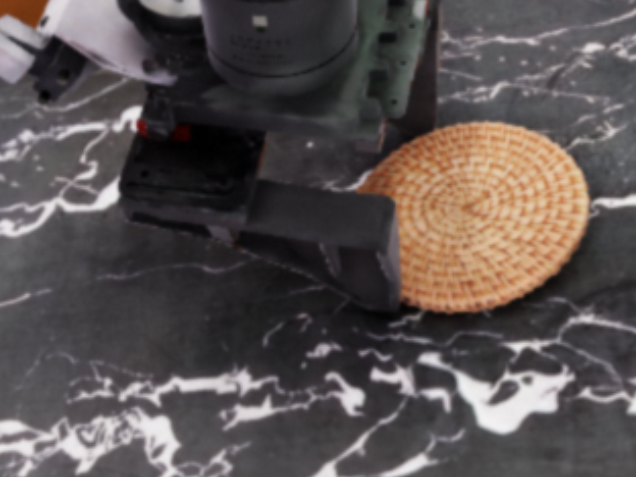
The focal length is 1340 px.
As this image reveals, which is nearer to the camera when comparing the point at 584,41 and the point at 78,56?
the point at 78,56

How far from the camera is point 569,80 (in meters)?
0.613

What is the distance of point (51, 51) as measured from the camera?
521 millimetres

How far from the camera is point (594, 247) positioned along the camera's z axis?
55.4 cm

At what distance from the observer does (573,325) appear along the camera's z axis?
53.3 cm

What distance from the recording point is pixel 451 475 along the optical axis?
0.503 meters

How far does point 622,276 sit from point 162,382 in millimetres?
191

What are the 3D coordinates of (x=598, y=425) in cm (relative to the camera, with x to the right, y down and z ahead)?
(10.3, 6.9, 50.4)

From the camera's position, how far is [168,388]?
554 mm

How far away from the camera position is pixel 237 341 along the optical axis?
1.844ft

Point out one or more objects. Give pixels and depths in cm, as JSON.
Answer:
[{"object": "woven coaster", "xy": [453, 192], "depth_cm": 57.7}]

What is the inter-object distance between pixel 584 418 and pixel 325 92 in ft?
0.506

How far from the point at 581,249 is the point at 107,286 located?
20.6 centimetres

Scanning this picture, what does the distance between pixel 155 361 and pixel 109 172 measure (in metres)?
0.118

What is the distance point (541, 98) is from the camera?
24.01 inches

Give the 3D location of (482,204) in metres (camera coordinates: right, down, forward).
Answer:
(0.068, -0.014, 0.570)

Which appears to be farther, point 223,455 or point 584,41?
point 584,41
